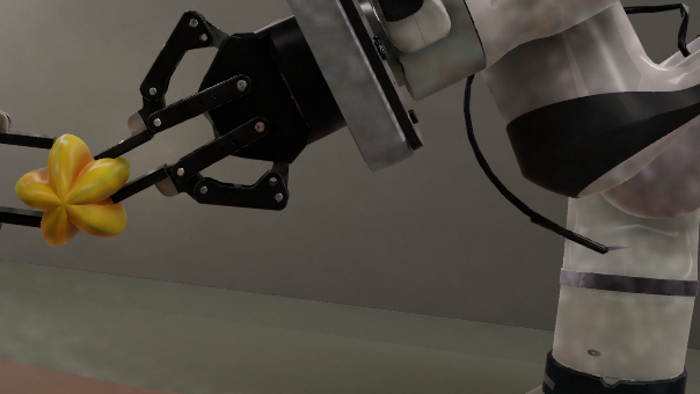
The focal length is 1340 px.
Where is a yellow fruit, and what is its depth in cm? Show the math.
Pixel: (88, 208)
Endpoints: (67, 242), (76, 136)
Size in pixels = √((76 - 67)² + (242 - 136)²) = 106 px
True size ≈ 6.7 cm
Distance = focal length · true size / size in pixels = 1340 · 6.7 / 106 = 84.7 cm
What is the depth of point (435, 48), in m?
0.77
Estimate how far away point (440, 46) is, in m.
0.77
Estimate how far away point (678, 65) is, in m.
0.84
